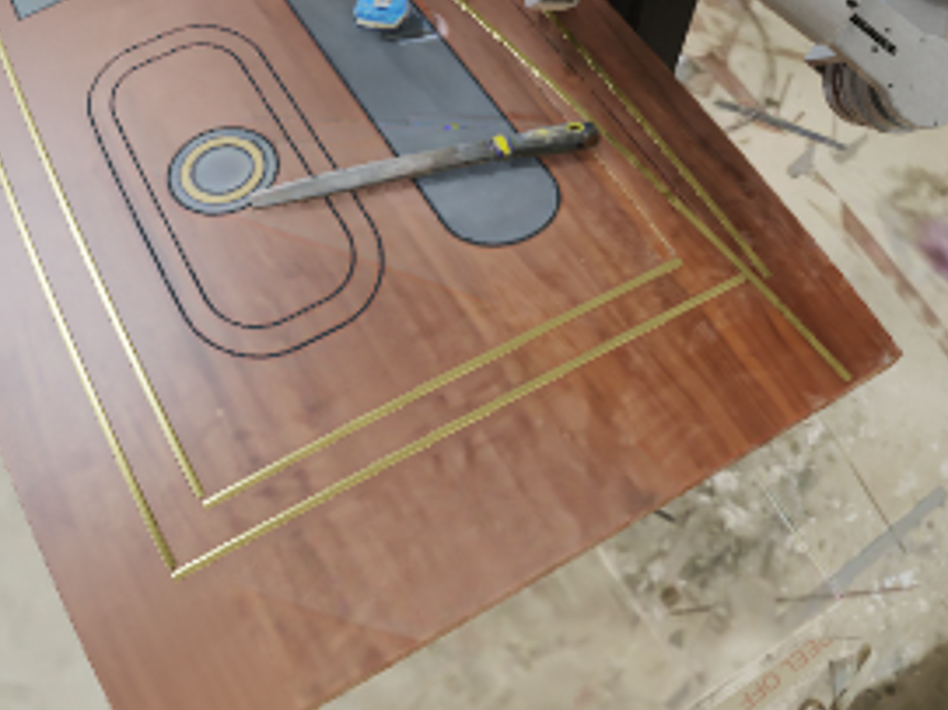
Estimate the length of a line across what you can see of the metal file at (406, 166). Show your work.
True span: about 38.4 cm
Endpoints: (249, 195), (598, 132)
Apparent span = sqrt((598 - 249)^2 + (195 - 132)^2) = 355 px
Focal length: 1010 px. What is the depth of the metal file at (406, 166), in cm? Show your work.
Distance from the camera = focal length * true span / apparent span = 1010 * 38.4 / 355 = 109.3 cm
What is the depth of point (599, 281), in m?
1.020
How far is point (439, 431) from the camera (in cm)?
94.0
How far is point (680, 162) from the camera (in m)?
1.089
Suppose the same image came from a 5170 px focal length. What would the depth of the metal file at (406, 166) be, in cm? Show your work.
Distance from the camera = focal length * true span / apparent span = 5170 * 38.4 / 355 = 559.2 cm
